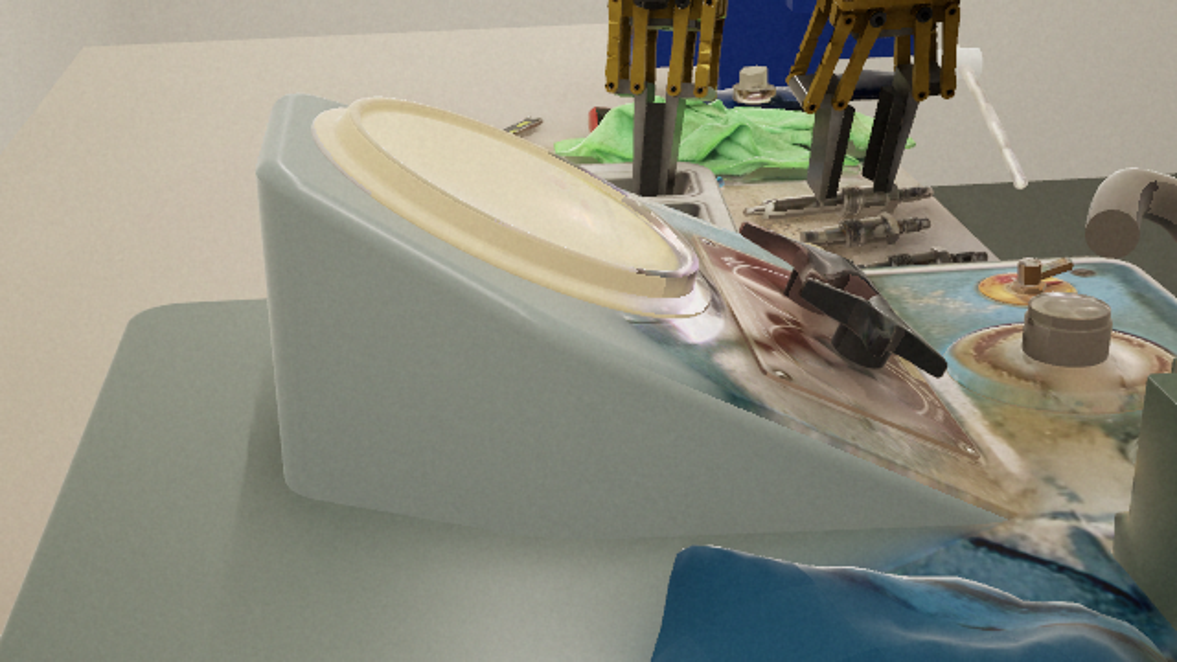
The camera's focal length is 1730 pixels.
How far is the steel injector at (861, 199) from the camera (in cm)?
125.7
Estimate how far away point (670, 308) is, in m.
0.570
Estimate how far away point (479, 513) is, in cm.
53.9
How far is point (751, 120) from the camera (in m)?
1.370
